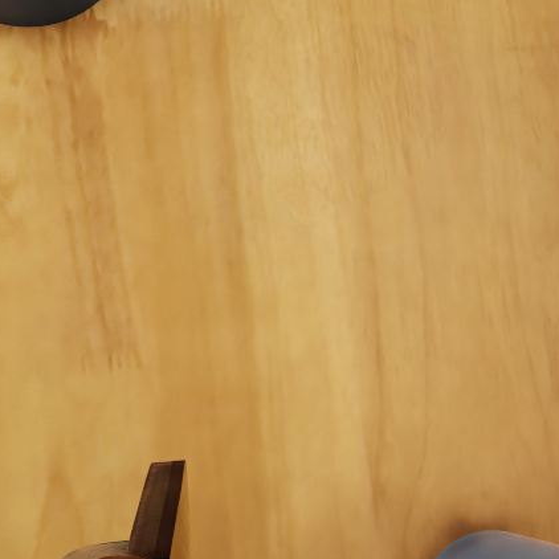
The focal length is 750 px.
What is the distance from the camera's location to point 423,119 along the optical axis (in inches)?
11.57

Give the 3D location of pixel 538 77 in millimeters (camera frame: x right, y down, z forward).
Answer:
(103, -81, 302)

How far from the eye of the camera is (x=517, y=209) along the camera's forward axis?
296 mm

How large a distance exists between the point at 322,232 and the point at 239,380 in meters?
0.064

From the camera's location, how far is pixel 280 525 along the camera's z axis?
274mm

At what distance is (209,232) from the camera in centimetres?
27.9

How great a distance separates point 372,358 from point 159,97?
0.416 feet

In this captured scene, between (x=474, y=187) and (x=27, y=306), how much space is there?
0.175 metres

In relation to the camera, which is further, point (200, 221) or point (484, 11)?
point (484, 11)

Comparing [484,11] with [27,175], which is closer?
[27,175]

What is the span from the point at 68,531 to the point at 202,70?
17.5cm

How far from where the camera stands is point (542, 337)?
29.4cm

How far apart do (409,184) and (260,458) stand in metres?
0.119

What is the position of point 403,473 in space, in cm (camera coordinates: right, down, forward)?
(4.7, 7.3, 28.2)

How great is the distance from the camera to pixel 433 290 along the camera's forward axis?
28.9cm

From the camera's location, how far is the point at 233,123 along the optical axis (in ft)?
0.929

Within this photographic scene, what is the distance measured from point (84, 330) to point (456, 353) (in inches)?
5.52

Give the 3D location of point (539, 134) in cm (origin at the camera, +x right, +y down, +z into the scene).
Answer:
(10.3, -5.8, 30.0)

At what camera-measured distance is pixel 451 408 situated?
286mm

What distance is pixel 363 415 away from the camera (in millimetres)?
281

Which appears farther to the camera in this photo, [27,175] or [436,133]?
[436,133]
